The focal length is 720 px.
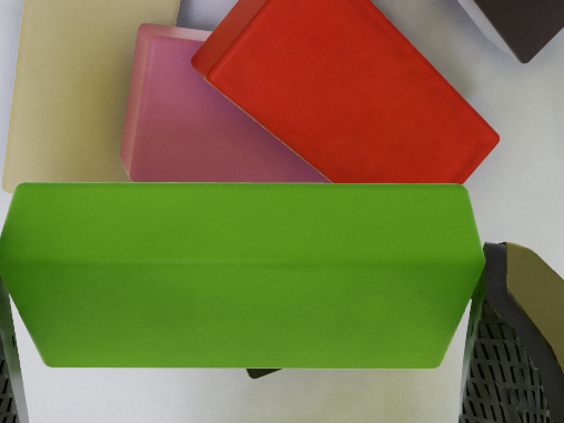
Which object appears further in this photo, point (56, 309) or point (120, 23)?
point (120, 23)

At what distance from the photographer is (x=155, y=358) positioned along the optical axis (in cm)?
10.6

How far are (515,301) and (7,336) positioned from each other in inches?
2.41

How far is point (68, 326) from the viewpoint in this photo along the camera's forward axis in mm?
98

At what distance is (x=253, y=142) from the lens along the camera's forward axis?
142 mm

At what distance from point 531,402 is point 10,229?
6.2 cm

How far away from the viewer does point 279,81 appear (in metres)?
0.12

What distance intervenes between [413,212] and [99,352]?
0.161 feet

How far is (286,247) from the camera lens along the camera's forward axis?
88 mm

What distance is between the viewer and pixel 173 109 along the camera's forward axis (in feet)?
0.44

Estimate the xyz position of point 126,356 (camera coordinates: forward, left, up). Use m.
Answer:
(0.105, 0.023, -0.021)

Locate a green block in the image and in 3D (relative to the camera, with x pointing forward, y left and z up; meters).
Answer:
(413, 296), at (0.093, -0.017, -0.011)

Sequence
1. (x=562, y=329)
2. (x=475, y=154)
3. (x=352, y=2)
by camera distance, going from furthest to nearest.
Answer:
(x=475, y=154) > (x=352, y=2) > (x=562, y=329)

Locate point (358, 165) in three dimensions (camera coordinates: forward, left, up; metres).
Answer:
(0.139, -0.015, 0.009)

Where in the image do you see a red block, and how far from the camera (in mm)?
(371,104), 134 mm

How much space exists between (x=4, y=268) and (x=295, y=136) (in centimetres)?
6.1

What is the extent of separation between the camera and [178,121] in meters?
0.13

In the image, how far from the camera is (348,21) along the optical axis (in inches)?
4.92

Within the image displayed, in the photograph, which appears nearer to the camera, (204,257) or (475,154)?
(204,257)
